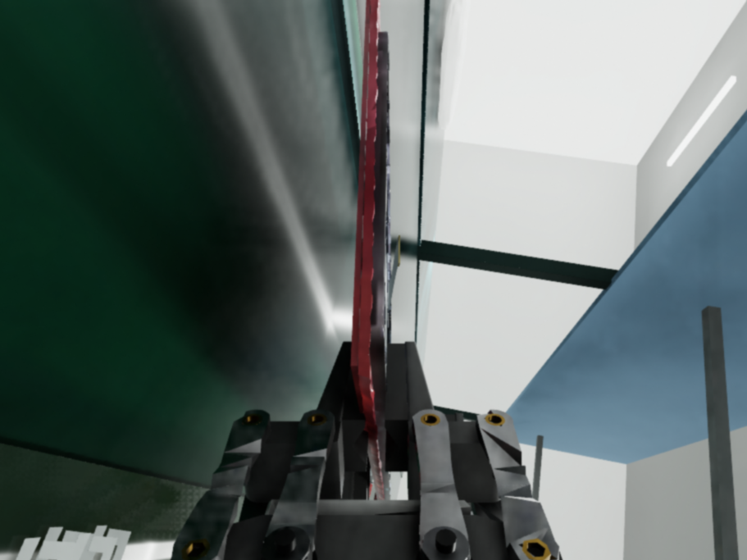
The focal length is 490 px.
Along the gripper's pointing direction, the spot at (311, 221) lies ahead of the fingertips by 7 inches.
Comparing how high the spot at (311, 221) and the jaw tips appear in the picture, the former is higher.
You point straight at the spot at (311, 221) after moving 2 inches to the left and 1 inch up.
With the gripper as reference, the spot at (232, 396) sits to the left.
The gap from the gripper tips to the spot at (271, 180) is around 5 inches.
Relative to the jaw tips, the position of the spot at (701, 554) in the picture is lower.
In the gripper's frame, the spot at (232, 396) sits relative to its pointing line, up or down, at 2 inches down.
